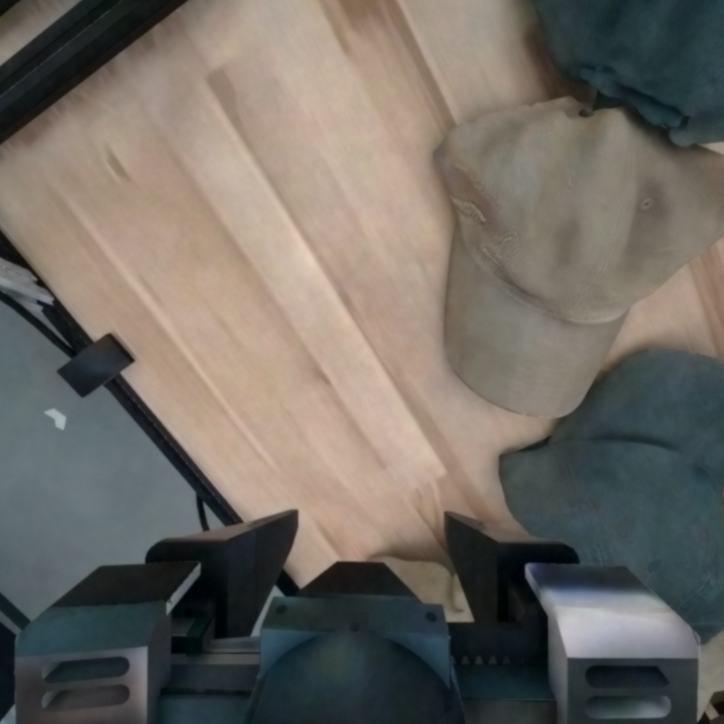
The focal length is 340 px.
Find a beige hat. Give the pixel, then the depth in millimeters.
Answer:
(623,213), 176 millimeters

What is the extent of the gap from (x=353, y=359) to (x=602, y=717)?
0.228 meters

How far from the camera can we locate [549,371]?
0.233 m

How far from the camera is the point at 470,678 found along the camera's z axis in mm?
106

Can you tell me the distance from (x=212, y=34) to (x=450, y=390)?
31.6 cm

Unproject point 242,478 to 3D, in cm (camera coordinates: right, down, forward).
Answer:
(-10.6, 10.0, 33.9)

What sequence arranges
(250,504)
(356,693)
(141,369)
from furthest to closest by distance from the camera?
(250,504) > (141,369) > (356,693)

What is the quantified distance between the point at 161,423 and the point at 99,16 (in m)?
0.296

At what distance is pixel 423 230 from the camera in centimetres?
24.7

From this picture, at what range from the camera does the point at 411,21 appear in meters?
0.198

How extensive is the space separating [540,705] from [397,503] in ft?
0.799

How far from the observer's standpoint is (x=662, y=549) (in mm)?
235

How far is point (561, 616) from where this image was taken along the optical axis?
0.313ft

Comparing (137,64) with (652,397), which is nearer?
(137,64)

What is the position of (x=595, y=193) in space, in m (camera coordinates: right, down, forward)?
(0.137, -0.101, 0.174)

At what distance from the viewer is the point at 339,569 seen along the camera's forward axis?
11.1 centimetres

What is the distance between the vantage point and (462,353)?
0.849 ft

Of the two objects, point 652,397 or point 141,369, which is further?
point 141,369
